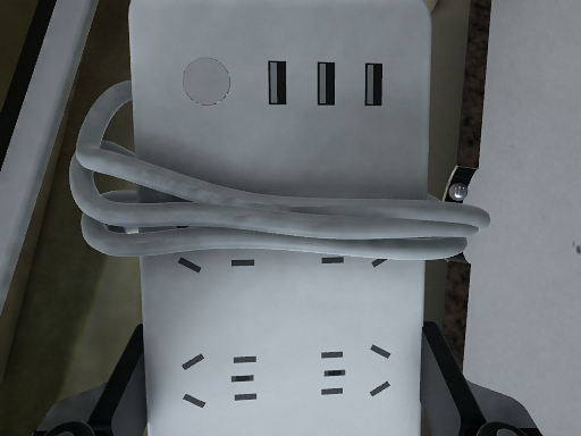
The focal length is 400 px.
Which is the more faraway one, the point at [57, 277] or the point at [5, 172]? The point at [57, 277].
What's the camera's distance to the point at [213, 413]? Approximately 11.9 centimetres.
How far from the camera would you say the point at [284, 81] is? Approximately 11.2 centimetres.
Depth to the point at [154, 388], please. Approximately 11.7 centimetres.
